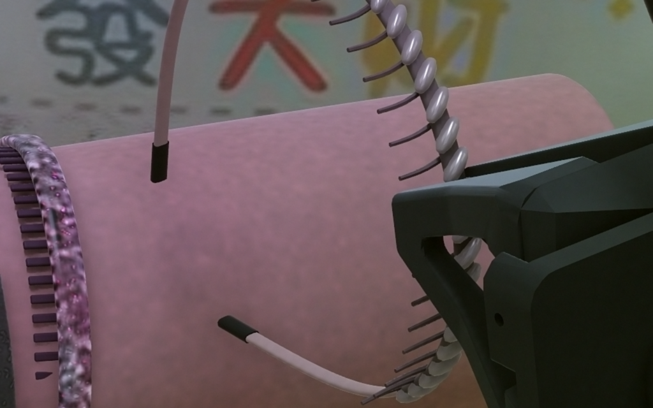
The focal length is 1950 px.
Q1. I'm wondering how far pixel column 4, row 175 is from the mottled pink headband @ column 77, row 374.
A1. 6.9 centimeters.

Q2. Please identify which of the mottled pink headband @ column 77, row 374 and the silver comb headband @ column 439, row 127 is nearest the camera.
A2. The silver comb headband.

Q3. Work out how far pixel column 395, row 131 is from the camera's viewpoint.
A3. 62.1 centimeters.

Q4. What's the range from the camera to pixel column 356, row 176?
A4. 60.4 centimeters.

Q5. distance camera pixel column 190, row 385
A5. 57.8 centimeters.

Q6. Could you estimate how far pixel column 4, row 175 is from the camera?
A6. 58.9 centimeters.

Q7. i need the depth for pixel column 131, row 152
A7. 60.4 centimeters.

